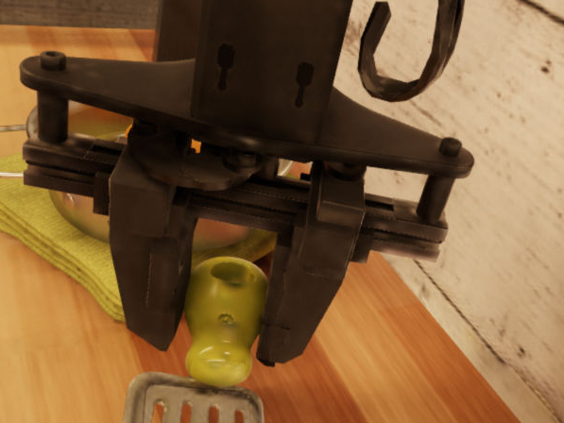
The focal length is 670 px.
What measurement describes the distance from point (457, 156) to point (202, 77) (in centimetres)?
6.0

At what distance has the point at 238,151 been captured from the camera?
0.15 meters

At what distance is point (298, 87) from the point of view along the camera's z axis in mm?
137

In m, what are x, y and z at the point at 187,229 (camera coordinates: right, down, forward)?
(-0.022, 0.005, 0.166)

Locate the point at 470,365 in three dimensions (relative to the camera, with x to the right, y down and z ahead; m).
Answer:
(0.068, 0.055, 0.234)

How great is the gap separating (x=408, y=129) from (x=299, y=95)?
3.4 centimetres

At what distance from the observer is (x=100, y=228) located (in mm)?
241

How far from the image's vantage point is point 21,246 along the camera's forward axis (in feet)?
0.83

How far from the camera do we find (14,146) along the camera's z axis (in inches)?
12.16

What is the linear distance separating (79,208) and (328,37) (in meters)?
0.14

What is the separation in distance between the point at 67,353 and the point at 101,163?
0.278 feet

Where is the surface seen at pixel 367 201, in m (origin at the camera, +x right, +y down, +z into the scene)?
(0.021, -0.002, 0.163)

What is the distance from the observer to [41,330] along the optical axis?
0.728 ft

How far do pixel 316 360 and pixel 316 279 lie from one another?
0.241ft

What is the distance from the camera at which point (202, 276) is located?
184mm

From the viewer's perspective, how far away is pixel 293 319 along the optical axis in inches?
6.67

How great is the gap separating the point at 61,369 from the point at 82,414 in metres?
0.02

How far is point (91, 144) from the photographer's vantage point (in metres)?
0.16
